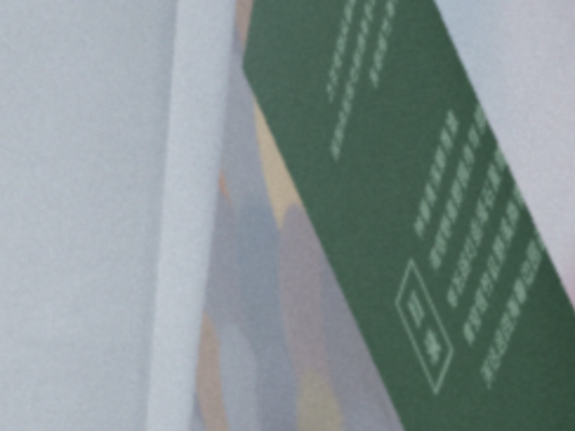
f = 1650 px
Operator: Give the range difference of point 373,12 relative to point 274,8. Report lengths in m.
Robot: -0.062 m.
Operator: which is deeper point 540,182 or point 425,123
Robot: Point 425,123.
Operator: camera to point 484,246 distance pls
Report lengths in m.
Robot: 0.310 m.
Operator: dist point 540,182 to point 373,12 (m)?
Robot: 0.090 m.
